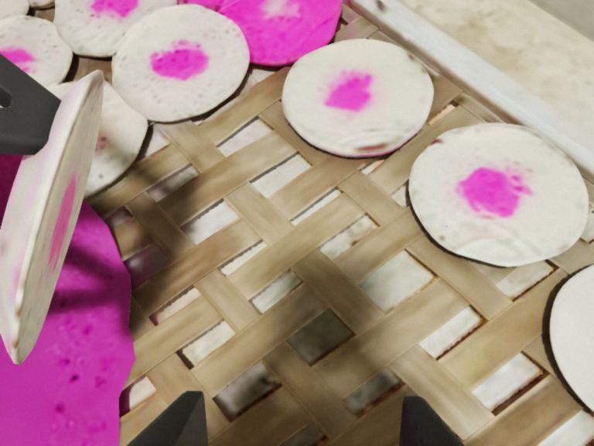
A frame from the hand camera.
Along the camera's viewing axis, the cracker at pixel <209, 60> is 392 mm out.
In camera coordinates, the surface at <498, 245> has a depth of 312 mm.
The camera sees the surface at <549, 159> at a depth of 336 mm.
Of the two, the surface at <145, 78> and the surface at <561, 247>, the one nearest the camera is the surface at <561, 247>.
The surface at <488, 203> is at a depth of 325 mm.
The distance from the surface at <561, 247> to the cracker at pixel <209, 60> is 219 mm.
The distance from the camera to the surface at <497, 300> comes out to 313 mm.
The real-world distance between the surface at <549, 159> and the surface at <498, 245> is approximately 59 mm.
